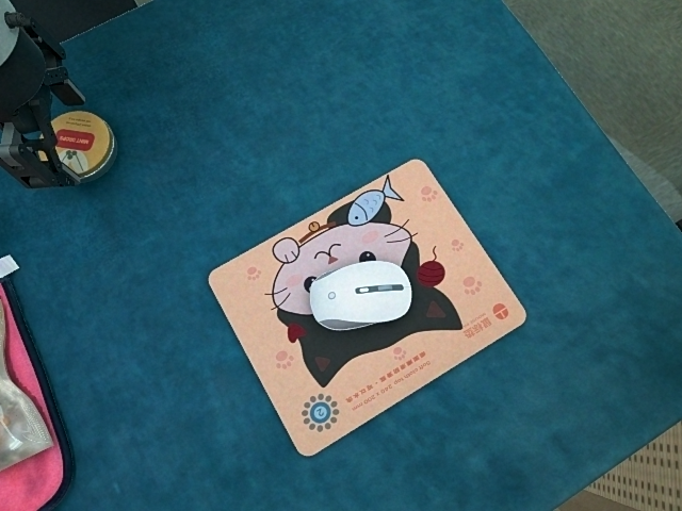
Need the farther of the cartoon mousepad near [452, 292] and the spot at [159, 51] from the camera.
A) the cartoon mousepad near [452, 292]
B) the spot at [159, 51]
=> B
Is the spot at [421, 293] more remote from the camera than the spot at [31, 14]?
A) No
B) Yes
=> A
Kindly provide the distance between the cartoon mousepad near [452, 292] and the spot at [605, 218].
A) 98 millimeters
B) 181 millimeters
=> B
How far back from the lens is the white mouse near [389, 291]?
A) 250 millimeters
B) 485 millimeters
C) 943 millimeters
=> B
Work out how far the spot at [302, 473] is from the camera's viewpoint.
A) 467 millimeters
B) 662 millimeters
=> A
